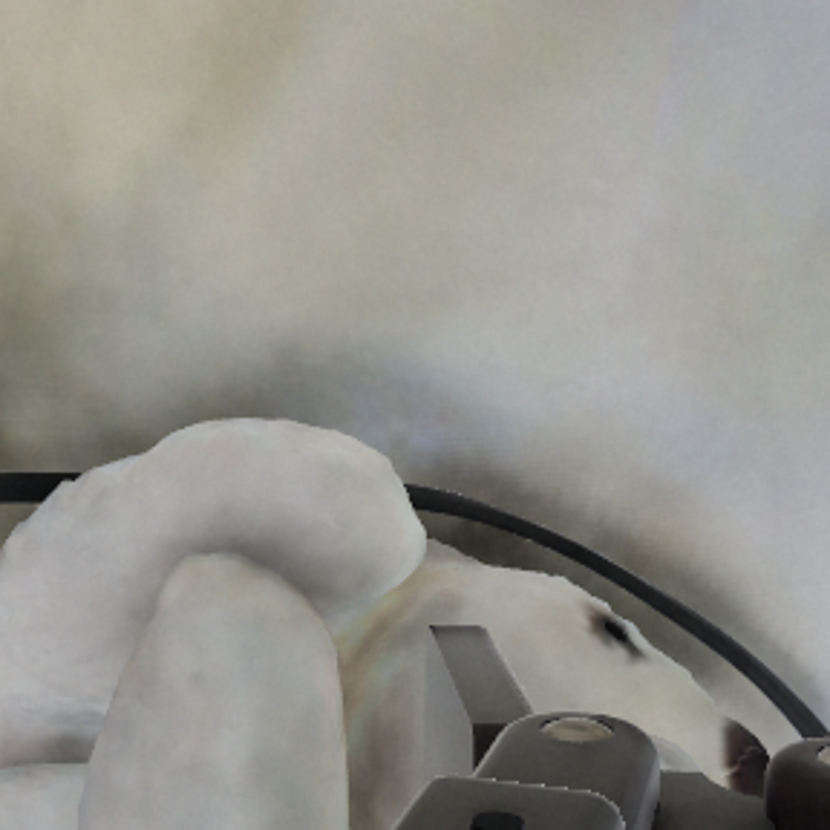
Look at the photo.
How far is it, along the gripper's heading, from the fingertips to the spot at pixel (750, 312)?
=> around 0.054 m
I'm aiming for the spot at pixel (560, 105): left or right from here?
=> right
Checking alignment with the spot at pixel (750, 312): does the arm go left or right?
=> right
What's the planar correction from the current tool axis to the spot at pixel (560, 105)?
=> right 0.046 m; up 0.070 m
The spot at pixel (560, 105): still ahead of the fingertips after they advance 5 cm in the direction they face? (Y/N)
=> N
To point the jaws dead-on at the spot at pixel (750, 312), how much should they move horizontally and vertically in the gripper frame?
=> right 0.077 m; up 0.042 m
